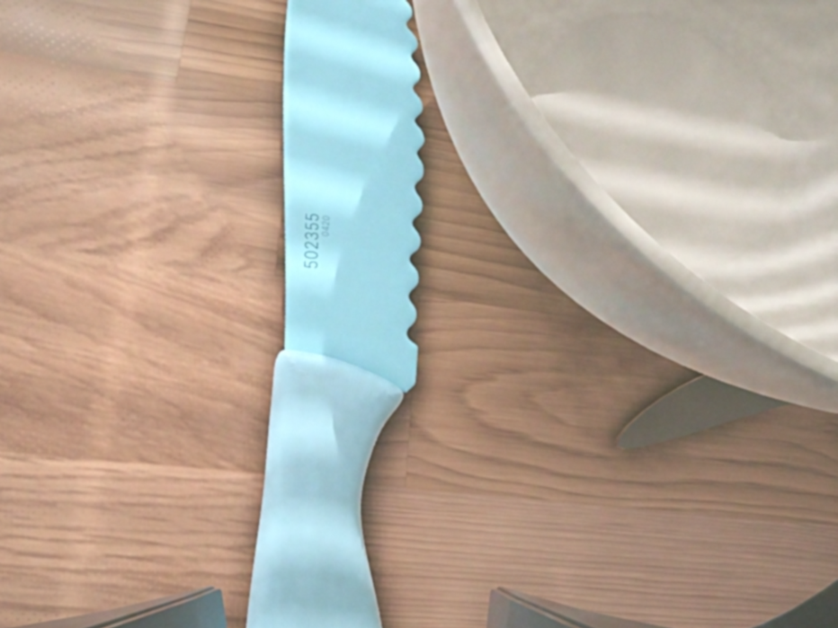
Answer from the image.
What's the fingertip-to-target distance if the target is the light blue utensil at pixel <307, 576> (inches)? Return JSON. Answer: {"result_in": 0.7}
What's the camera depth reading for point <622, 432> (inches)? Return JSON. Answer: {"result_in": 6.8}
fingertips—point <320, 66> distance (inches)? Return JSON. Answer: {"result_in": 5.4}
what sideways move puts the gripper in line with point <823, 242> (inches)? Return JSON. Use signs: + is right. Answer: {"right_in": 5.3}
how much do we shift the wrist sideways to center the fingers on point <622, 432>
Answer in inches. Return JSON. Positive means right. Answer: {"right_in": 2.8}
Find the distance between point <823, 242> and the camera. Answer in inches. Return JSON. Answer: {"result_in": 7.4}
